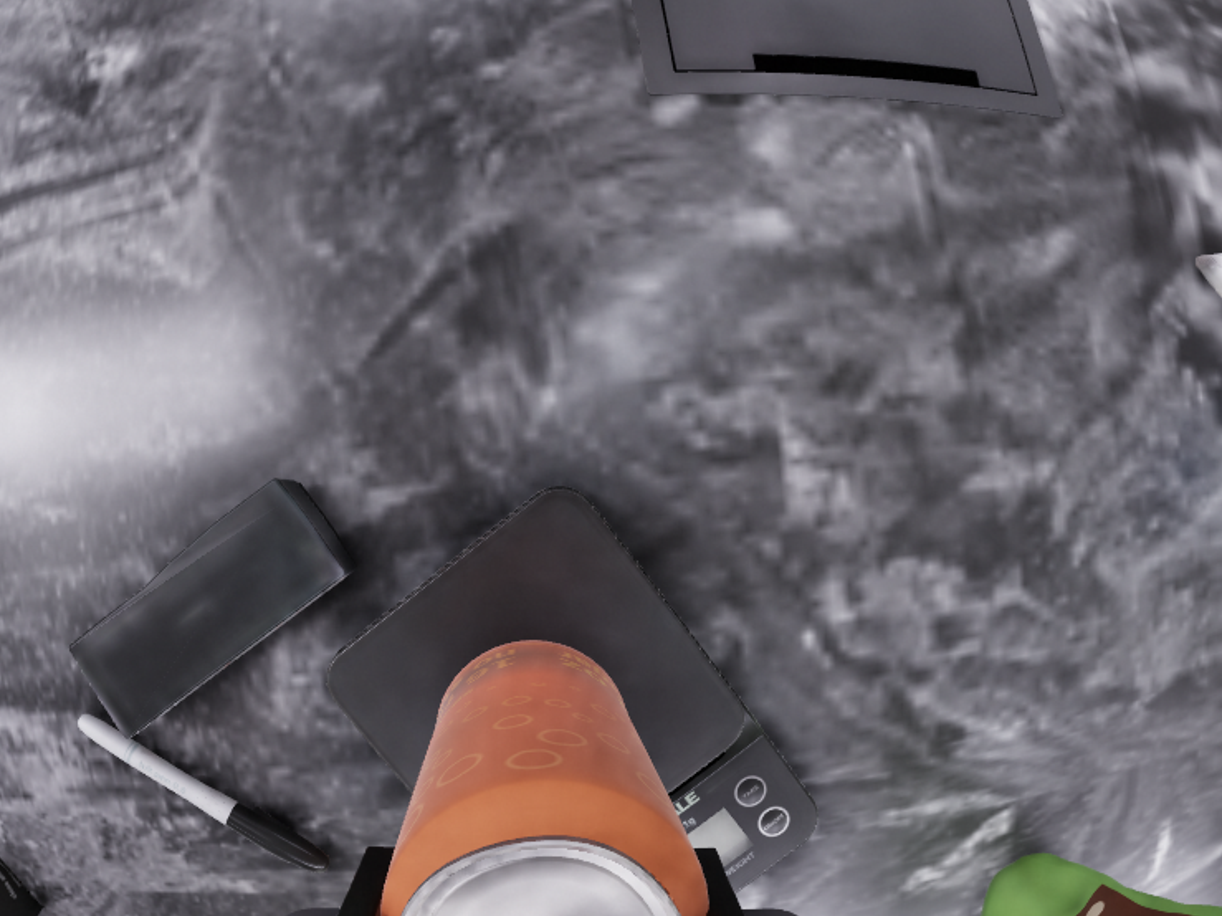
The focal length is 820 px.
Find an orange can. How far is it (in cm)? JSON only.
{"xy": [528, 906], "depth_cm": 13.3}
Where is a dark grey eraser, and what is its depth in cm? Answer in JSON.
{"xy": [152, 670], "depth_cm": 31.5}
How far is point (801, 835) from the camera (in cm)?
33.8
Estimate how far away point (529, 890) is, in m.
0.13
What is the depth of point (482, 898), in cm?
13.2
